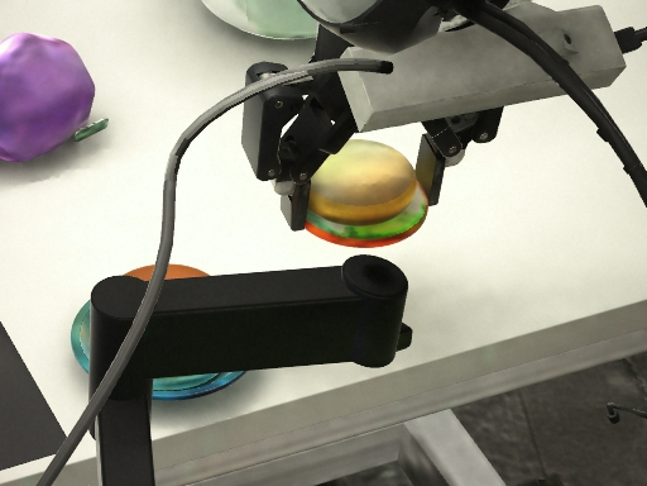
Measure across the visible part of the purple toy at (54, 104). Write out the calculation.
True span ≈ 6.5 cm
Opposite edges: (54, 37), (54, 150)
Span in pixels = 150 − 37 = 113 px
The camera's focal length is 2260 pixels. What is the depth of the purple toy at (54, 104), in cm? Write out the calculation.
Distance = focal length × true span ÷ span in pixels = 2260 × 6.5 ÷ 113 = 130.0 cm
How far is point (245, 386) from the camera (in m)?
1.195
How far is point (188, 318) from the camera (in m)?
0.861
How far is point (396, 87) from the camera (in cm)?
104.1
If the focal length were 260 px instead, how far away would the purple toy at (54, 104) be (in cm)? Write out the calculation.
Distance = focal length × true span ÷ span in pixels = 260 × 6.5 ÷ 113 = 15.0 cm
